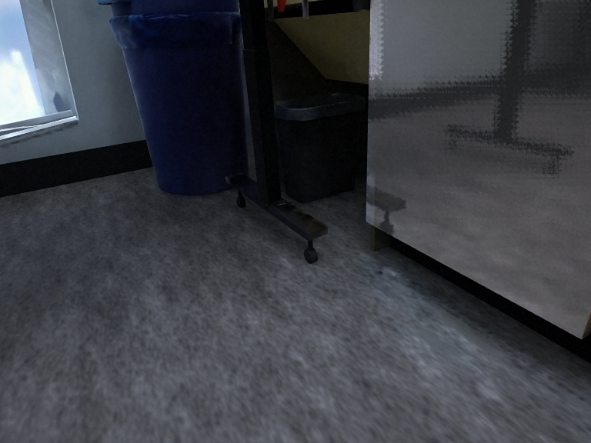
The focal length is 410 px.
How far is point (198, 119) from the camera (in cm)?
162.4
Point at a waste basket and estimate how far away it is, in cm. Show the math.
Position in the image: (330, 171)
Endpoints: (317, 94), (332, 196)
Size in the image = √((332 - 317)² + (196 - 94)²) = 103 px
Physical size ≈ 42.7 cm
Depth = focal length × physical size / size in the image = 410 × 42.7 / 103 = 170.0 cm
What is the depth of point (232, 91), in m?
1.676
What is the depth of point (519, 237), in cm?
77.0
